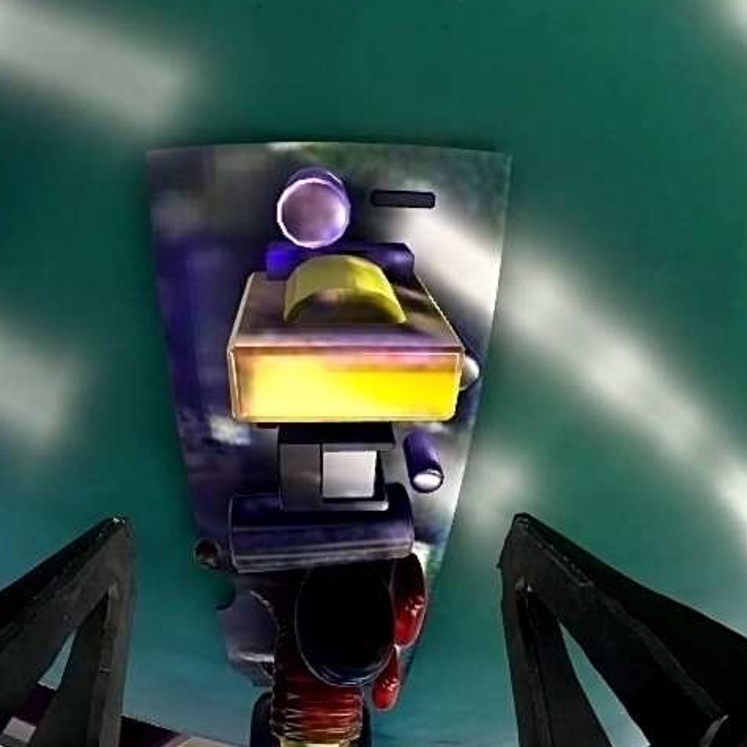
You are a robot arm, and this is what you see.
how far is point x=208, y=103 off the gripper centerline, left or right? Tell me briefly.
Answer:
19 mm to the left or so.
Determine the displacement, expressed in the gripper frame, that brings the fingertips to point x=55, y=459. Reply in plain English.
Answer:
Estimate: 65 mm to the left, 6 mm up and 19 mm forward.
camera view, up or down, to get the fingers pointed at point x=259, y=8
Tell me briefly.
Answer:
Head up to aim at point x=259, y=8.
Tell me whether the jaws would still fall short of point x=259, y=8 once pushed 50 mm along their axis. True or false?
Answer:
False
L/R offset to point x=259, y=8 from the tips? Tell me briefly.
Answer:
Roughly 10 mm to the left.
Forward gap along the tool axis between gripper tips and point x=208, y=103? Tell me briefly.
Answer:
Point x=208, y=103 is 18 mm ahead.
